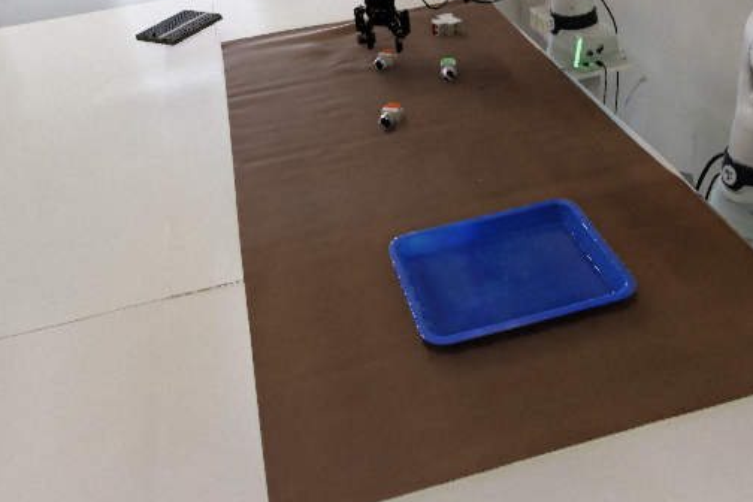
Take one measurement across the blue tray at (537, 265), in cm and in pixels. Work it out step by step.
Physical size ≈ 33.4 cm
Edge pixels: (405, 295), (607, 244)
Size in pixels = √((607 − 405)² + (295 − 244)²) = 208 px
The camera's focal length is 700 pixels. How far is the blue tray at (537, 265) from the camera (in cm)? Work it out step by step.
Depth = focal length × physical size ÷ size in pixels = 700 × 33.4 ÷ 208 = 112.4 cm
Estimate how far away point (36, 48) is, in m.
2.12
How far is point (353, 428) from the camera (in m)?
0.93
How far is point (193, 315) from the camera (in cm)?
112.3
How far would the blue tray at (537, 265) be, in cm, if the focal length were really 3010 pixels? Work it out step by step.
Depth = focal length × physical size ÷ size in pixels = 3010 × 33.4 ÷ 208 = 483.3 cm
